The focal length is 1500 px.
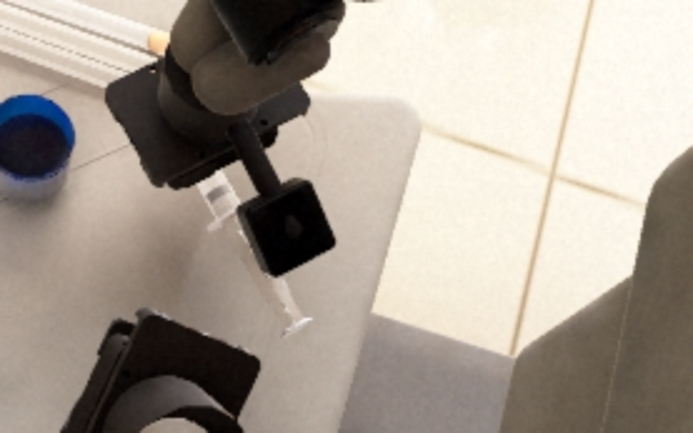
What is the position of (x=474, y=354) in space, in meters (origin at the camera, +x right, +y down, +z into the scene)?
(0.125, 0.136, 1.510)

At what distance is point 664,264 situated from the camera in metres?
0.604

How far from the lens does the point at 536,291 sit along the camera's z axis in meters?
1.751

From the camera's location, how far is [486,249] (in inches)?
69.09

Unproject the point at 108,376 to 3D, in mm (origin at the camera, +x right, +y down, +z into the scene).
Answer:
(-109, 74, 689)

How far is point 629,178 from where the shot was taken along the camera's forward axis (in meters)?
1.814

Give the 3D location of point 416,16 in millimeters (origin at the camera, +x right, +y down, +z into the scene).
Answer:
(85, -244, 1824)

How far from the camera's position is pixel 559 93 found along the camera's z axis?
1.830 metres

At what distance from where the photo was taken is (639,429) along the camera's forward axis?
0.575 m

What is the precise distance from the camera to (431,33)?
1.821 m

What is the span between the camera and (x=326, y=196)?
1012 mm

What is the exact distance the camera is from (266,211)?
806 mm

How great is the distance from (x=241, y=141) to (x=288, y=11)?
10.7cm
